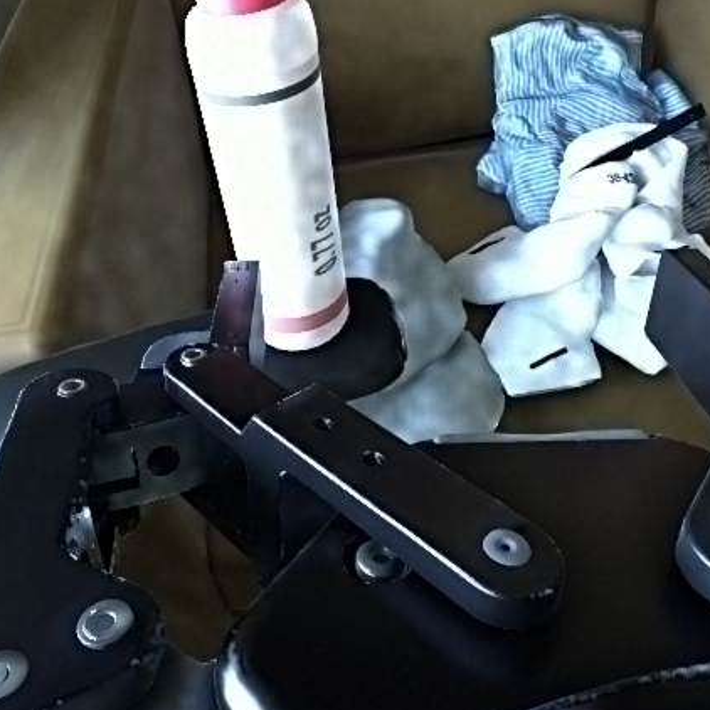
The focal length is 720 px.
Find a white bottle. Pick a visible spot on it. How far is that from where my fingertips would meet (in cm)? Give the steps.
Where the fingertips would meet: pixel (445, 272), depth ≈ 17.1 cm
White bottle: pixel (273, 103), depth ≈ 21.1 cm
Ahead = object depth − fingertip depth = 21.1 − 17.1 = 4.0 cm
Right of the fingertips ≈ -4.3 cm
Down from the fingertips ≈ -5.2 cm
Straight-line distance = √(ahead² + right² + down²) = √(4.0² + (-4.3)² + (-5.2)²) = 7.8 cm
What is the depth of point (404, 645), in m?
0.072
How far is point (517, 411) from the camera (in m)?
0.592
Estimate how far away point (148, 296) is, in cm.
53.3
